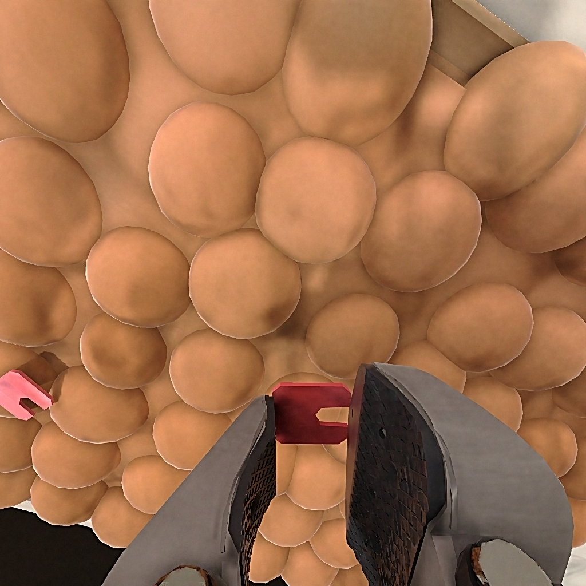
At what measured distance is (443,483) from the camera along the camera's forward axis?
4.1cm

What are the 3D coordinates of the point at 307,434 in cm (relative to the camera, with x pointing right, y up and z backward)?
(0.4, -4.4, -8.9)

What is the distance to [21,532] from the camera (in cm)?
71.1

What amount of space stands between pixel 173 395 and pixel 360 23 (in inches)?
6.61

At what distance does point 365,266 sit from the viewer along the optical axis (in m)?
0.120

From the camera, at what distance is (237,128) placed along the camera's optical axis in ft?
0.315

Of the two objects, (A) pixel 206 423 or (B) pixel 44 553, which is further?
(B) pixel 44 553

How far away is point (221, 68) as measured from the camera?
8.8 centimetres

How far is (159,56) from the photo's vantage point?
0.094 meters

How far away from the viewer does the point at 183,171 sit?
0.094m

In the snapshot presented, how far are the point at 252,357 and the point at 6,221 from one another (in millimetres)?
103

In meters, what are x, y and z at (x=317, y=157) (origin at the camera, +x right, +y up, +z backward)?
(0.008, 0.045, -0.095)

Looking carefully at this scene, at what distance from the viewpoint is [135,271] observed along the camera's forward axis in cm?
11.0

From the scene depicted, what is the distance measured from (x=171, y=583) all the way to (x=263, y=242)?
94 millimetres

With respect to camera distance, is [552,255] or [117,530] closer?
[552,255]

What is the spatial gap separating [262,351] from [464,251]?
9.6cm

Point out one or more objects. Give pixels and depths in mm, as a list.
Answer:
- red bread tag [296, 396]: 83 mm

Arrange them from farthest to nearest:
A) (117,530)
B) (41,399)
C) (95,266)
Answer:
(117,530) > (41,399) > (95,266)
